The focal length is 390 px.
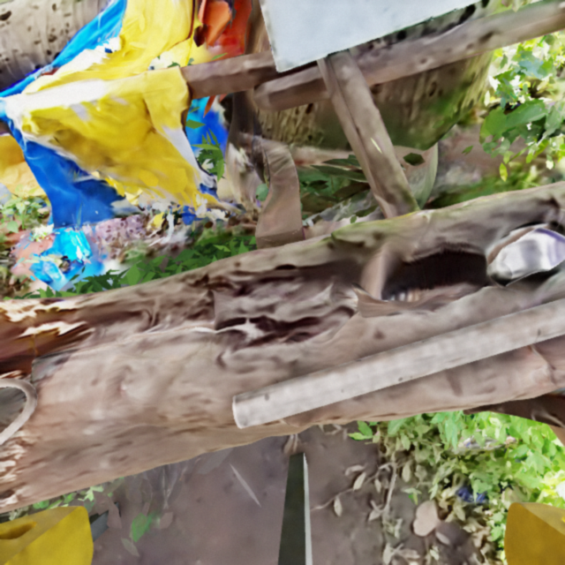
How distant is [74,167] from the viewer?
79.7 centimetres

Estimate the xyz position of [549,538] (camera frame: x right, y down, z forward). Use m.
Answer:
(0.047, 0.045, 0.069)

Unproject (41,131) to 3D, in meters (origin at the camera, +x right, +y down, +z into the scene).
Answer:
(-0.423, -0.264, 0.691)

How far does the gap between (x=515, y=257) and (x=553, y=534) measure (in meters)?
0.330

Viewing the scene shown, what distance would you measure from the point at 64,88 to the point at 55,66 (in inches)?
22.60

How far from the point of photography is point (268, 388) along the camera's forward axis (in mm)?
317

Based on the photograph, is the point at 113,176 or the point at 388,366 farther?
the point at 113,176

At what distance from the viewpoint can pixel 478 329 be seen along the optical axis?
0.315 meters

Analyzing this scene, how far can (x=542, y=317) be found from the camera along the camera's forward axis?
311 millimetres

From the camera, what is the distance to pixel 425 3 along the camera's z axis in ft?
1.957

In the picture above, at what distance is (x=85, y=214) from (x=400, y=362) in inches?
32.30

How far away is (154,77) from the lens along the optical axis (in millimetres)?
674

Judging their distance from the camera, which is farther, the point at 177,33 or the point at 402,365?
the point at 177,33

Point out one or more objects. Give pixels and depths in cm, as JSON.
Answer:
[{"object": "curved beige-grey hook", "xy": [29, 393], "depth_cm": 34.9}, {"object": "long grey pipe", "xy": [353, 374], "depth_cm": 31.0}]

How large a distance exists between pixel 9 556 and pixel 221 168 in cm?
111.1

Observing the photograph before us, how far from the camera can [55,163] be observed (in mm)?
758

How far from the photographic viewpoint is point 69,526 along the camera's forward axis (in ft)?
0.249

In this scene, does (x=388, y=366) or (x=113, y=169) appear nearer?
(x=388, y=366)
